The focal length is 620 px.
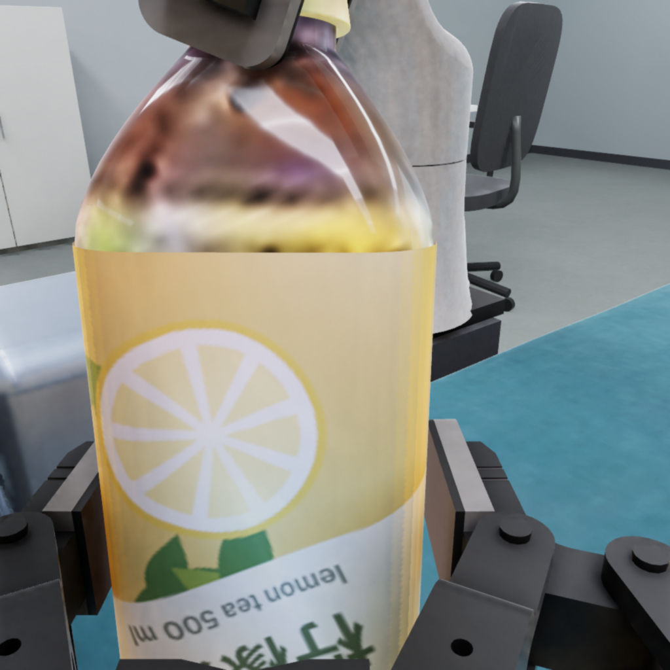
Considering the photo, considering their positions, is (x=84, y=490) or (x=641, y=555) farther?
(x=84, y=490)

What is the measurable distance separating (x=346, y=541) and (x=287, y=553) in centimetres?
1.0

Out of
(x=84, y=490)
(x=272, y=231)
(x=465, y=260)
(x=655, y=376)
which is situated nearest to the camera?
(x=272, y=231)

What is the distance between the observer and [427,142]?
48.5 centimetres

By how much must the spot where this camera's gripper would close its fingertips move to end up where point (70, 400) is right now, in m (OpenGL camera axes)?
(-0.194, -0.023, -0.341)

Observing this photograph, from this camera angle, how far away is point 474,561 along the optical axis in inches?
3.60

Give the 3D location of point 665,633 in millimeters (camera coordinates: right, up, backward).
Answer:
(42, -38, -79)

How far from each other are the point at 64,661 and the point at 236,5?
8.4 centimetres

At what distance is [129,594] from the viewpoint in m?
0.109

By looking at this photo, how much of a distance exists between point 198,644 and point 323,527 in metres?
0.032

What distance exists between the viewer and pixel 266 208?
0.296 ft

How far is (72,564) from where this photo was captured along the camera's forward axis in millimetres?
105

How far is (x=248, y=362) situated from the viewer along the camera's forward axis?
3.74 inches

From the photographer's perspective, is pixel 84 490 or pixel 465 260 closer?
pixel 84 490

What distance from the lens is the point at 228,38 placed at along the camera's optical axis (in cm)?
9.0

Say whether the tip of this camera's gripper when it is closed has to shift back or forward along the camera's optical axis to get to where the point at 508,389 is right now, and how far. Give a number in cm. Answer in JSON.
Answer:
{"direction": "forward", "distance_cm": 32.0}

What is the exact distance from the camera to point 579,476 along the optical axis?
0.367m

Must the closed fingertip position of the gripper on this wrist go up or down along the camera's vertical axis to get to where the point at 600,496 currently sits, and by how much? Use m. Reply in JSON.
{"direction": "down", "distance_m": 0.063}

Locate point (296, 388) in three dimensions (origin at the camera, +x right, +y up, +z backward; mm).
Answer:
(-6, -8, -96)

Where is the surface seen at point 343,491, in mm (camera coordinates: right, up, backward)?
(1, -25, -101)

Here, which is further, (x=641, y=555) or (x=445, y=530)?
(x=445, y=530)

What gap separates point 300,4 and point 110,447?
7.5cm

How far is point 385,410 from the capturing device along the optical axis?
98 millimetres

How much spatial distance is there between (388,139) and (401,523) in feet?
0.208

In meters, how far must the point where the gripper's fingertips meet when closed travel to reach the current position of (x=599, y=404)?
0.360

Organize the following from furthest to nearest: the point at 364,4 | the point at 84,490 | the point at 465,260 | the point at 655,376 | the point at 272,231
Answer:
the point at 465,260 → the point at 655,376 → the point at 364,4 → the point at 84,490 → the point at 272,231

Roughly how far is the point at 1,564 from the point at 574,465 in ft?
1.141
